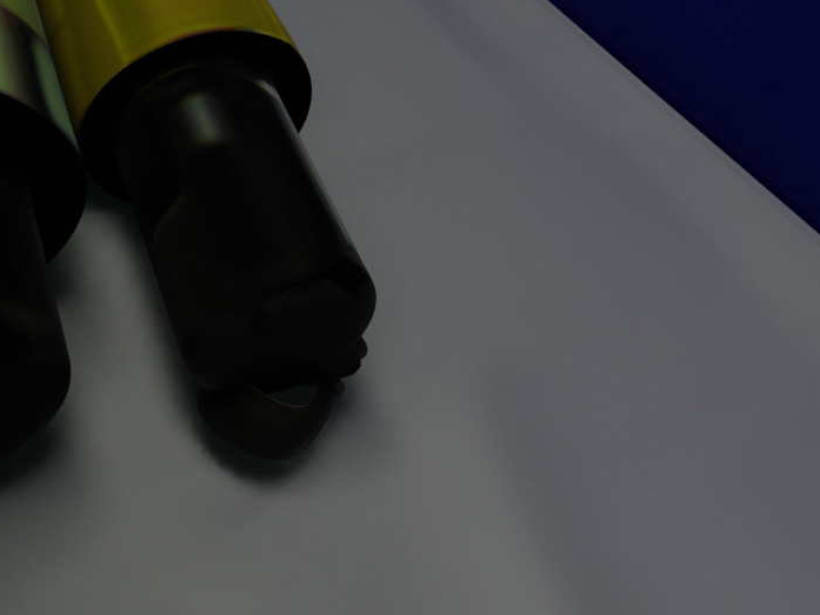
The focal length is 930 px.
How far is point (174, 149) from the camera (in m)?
0.159
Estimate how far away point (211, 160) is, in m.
0.155
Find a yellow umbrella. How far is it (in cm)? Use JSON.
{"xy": [179, 148], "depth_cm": 15.8}
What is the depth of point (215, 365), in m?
0.145
